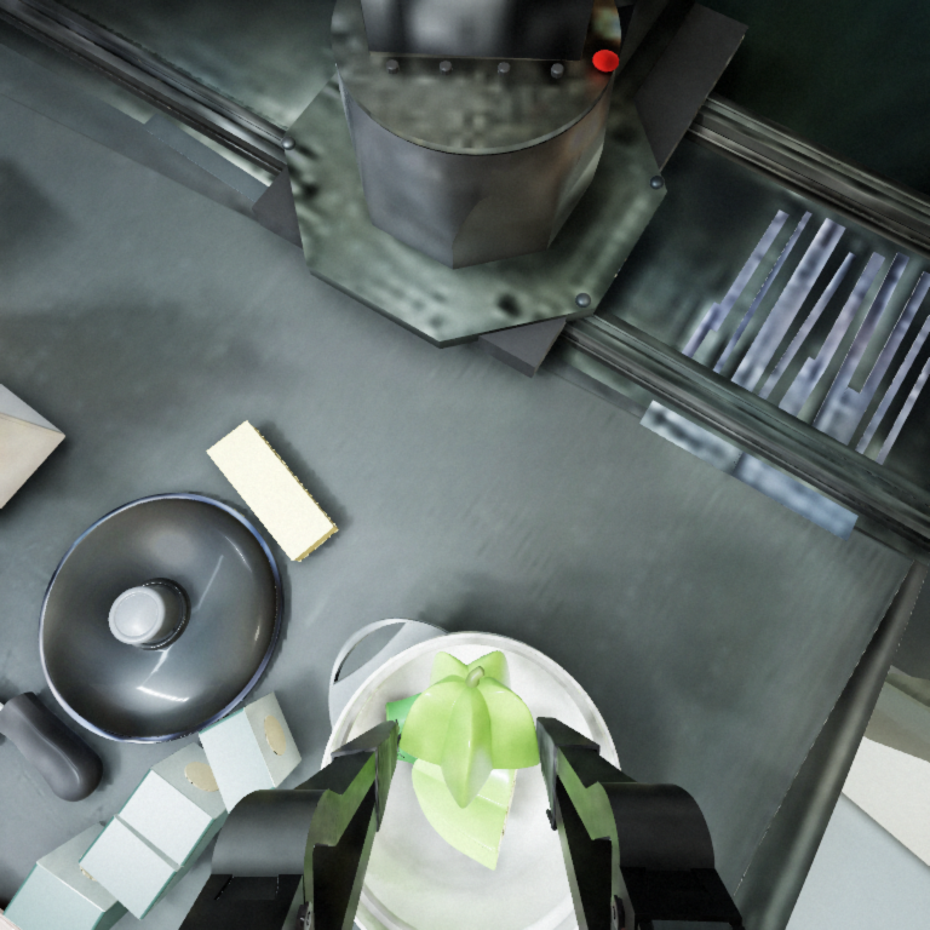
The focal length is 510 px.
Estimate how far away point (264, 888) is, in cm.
10.2
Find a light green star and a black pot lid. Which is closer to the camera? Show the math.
Light green star: pixel (495, 725), depth ~ 17.0 cm
Black pot lid: pixel (158, 662), depth ~ 24.7 cm
Compare the depths: 17.0 < 24.7
Answer: light green star
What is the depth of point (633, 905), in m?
0.095
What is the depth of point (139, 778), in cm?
24.8
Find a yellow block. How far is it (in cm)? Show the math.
Pixel: (286, 515)
Endpoints: (227, 435), (317, 547)
Size in pixels = sqrt((317 - 227)**2 + (547 - 435)**2) = 144 px
Physical size ~ 7.8 cm
Distance from the camera = focal length * physical size / size in pixels = 510 * 7.8 / 144 = 27.6 cm
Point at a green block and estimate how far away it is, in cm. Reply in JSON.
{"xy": [113, 848], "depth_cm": 21.0}
